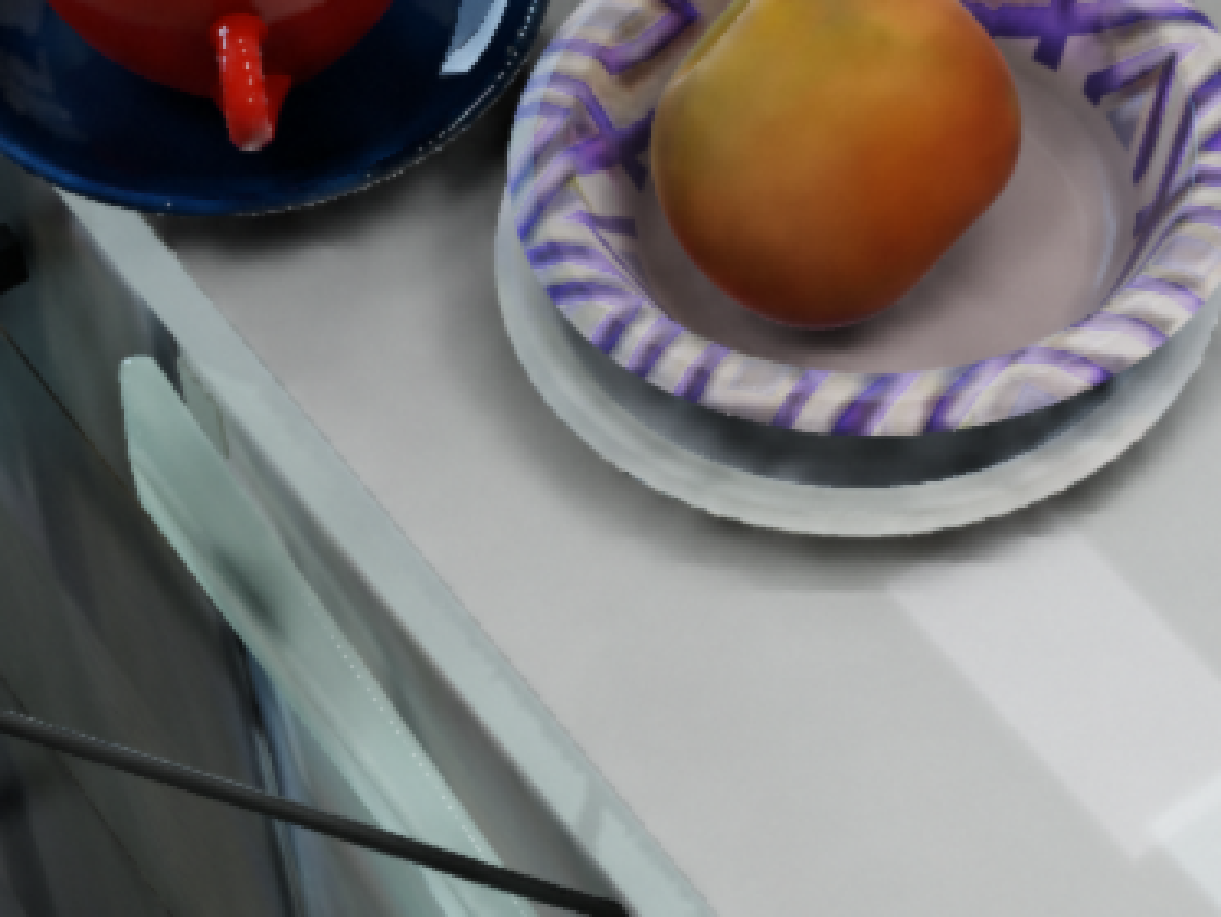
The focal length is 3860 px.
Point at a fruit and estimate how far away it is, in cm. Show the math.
Location: (908, 126)
Endpoints: (700, 268), (962, 6)
Span in the image = √((962 − 700)² + (268 − 6)²) = 371 px
True span ≈ 7.5 cm
Depth = focal length × true span ÷ span in the image = 3860 × 7.5 ÷ 371 = 78.0 cm
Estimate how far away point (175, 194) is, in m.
0.812
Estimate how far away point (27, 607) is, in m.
1.231
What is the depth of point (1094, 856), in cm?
71.9
